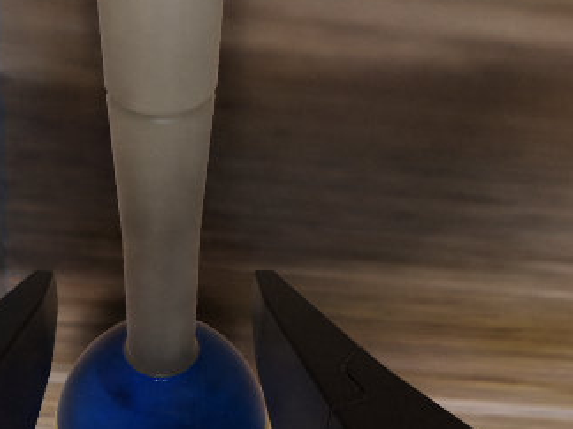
* **the spot at 388,262 distance from lens:** 20.0 cm
* **the spot at 515,392 distance from the spot at 239,156:** 14.1 cm
* **additional distance the spot at 515,392 beyond the spot at 434,73:** 10.4 cm
